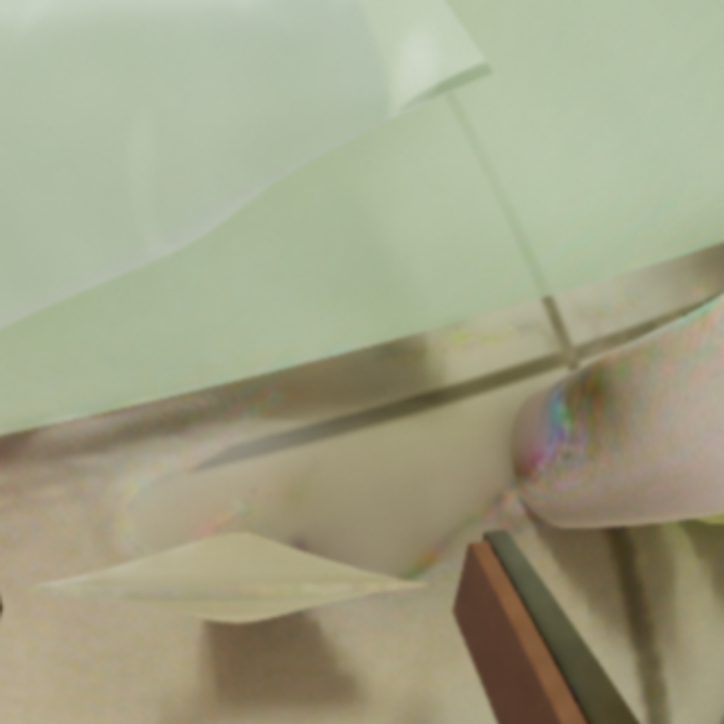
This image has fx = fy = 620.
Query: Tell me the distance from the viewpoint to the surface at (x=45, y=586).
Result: 8.1 cm, roughly.
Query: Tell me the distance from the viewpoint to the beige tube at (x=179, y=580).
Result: 9.0 cm, roughly.
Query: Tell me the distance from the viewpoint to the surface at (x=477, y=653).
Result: 8.7 cm, roughly.
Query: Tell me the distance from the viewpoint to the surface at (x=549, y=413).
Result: 22.3 cm, roughly.
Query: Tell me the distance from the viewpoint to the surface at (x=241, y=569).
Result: 10.0 cm, roughly.
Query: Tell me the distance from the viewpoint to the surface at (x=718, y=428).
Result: 14.4 cm, roughly.
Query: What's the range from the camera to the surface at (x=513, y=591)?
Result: 8.3 cm.
